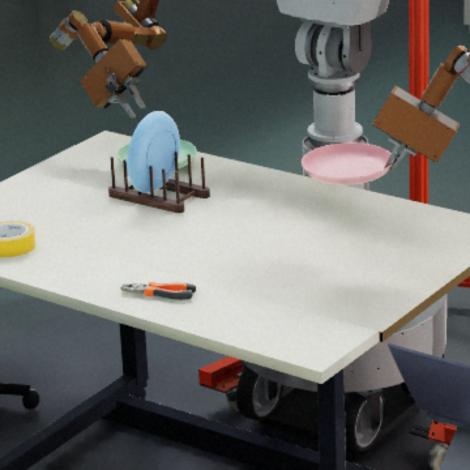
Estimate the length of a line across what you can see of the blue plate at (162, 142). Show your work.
Actual span ≈ 19.3 cm
Opposite edges: (146, 193), (160, 111)
Span in pixels = √((160 − 146)² + (193 − 111)²) = 83 px
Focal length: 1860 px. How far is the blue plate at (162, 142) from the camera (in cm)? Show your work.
Distance = focal length × actual span ÷ span in pixels = 1860 × 19.3 ÷ 83 = 432.5 cm
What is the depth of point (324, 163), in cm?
395.8
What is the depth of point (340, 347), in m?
3.627
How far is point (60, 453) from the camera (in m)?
4.772
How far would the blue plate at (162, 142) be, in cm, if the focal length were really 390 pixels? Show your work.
Distance = focal length × actual span ÷ span in pixels = 390 × 19.3 ÷ 83 = 90.7 cm
